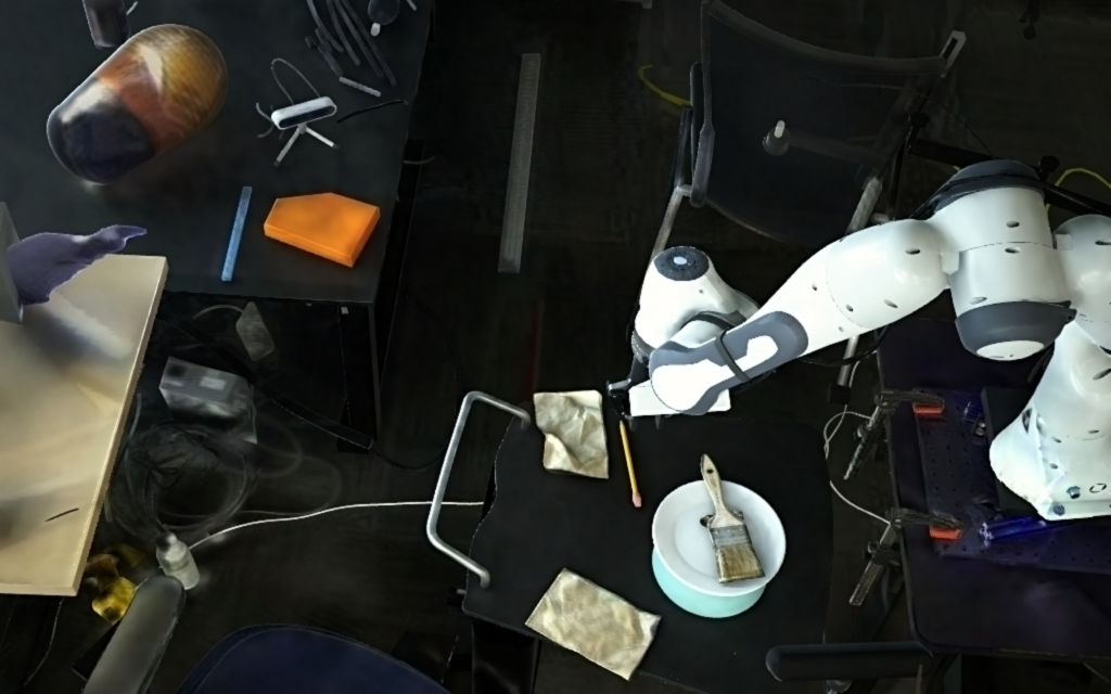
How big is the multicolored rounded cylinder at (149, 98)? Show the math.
Actual span ≈ 38.1 cm
Opposite edges: (70, 172), (212, 41)
Span in the image = √((212 - 70)² + (172 - 41)²) = 193 px
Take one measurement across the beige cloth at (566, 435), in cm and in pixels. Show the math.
Actual span ≈ 10.0 cm
Opposite edges: (545, 438), (605, 431)
Span in the image = √((605 - 545)² + (438 - 431)²) = 60 px
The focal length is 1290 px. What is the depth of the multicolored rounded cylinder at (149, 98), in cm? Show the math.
Distance from the camera = focal length × actual span / span in the image = 1290 × 38.1 / 193 = 254.7 cm
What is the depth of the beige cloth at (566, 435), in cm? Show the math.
Distance from the camera = focal length × actual span / span in the image = 1290 × 10.0 / 60 = 215.0 cm
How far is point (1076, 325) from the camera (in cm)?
162.3
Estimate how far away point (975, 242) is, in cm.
135.7
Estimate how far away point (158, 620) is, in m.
1.891
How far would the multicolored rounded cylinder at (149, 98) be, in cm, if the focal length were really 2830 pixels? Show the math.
Distance from the camera = focal length × actual span / span in the image = 2830 × 38.1 / 193 = 558.7 cm
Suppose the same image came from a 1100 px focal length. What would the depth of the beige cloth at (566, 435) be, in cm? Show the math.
Distance from the camera = focal length × actual span / span in the image = 1100 × 10.0 / 60 = 183.3 cm
